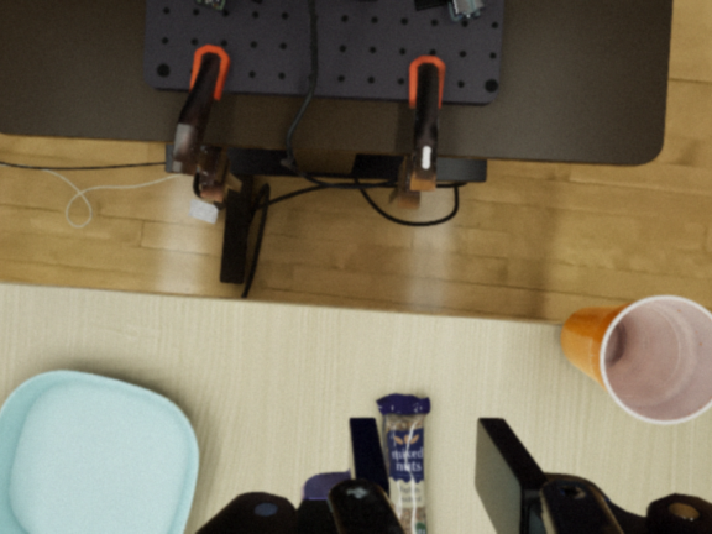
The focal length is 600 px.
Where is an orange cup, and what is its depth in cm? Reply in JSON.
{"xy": [691, 361], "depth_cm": 45.8}
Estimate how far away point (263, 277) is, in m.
1.255
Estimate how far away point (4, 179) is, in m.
1.268
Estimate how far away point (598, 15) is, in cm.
51.7
